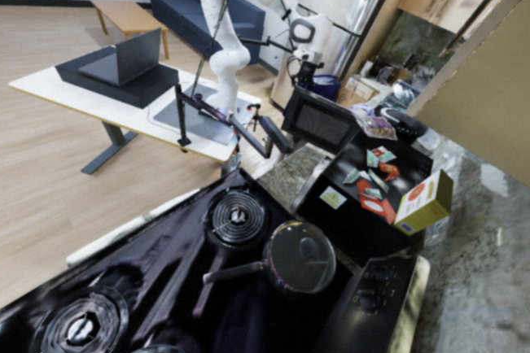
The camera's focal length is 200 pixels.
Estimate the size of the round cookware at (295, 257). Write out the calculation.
Physical size ≈ 20.2 cm
Opposite edges: (268, 257), (335, 257)
Size in the image = 335 − 268 = 67 px
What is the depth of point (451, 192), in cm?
51.2
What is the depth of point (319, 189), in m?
0.673
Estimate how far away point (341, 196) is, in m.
0.625
